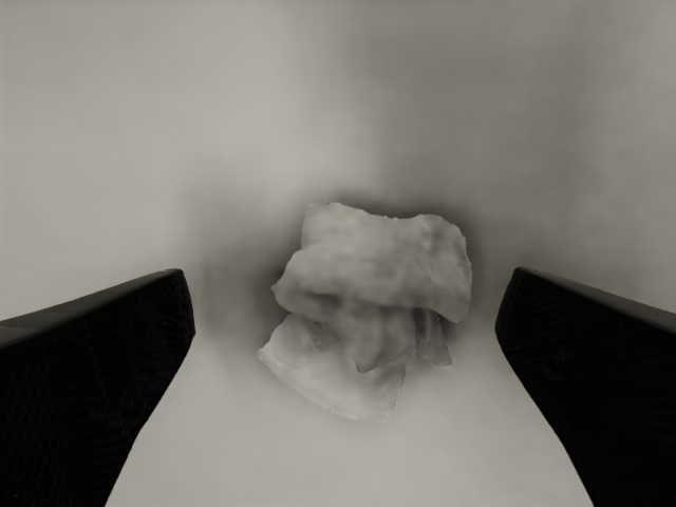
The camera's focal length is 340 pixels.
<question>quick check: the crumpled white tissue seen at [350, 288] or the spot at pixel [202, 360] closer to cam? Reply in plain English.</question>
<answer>The crumpled white tissue seen at [350, 288] is nearer the lens.</answer>
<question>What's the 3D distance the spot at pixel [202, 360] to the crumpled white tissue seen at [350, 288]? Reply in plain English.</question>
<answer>About 6.3 centimetres, straight-line.</answer>
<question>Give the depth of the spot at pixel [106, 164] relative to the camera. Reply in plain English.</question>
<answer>Maybe 9.4 centimetres.</answer>
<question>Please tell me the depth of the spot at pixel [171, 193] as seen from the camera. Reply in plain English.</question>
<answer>9.7 centimetres, roughly.</answer>
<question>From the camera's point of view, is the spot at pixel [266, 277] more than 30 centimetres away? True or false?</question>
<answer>False.</answer>
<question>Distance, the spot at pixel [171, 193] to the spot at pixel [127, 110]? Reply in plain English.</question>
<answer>Roughly 2.3 centimetres.</answer>
